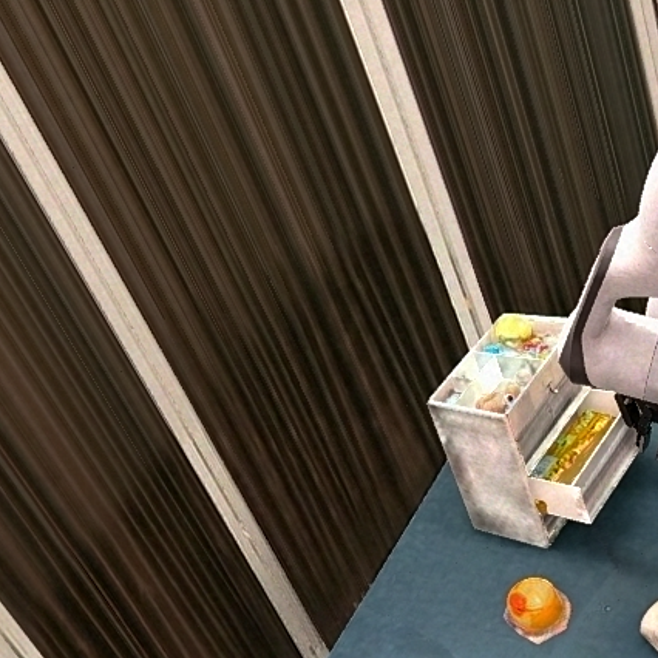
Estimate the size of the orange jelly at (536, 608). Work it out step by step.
True span ≈ 8.0 cm
Endpoints: (514, 586), (559, 631)
Apparent span = √((559 − 514)² + (631 − 586)²) = 64 px
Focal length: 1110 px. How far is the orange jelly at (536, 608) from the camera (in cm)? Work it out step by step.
Depth = focal length × true span ÷ apparent span = 1110 × 8.0 ÷ 64 = 138.8 cm
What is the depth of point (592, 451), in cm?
155.5
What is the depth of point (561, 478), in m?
1.515
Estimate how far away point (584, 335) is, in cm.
126.2
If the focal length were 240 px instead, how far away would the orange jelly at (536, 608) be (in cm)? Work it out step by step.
Depth = focal length × true span ÷ apparent span = 240 × 8.0 ÷ 64 = 30.0 cm
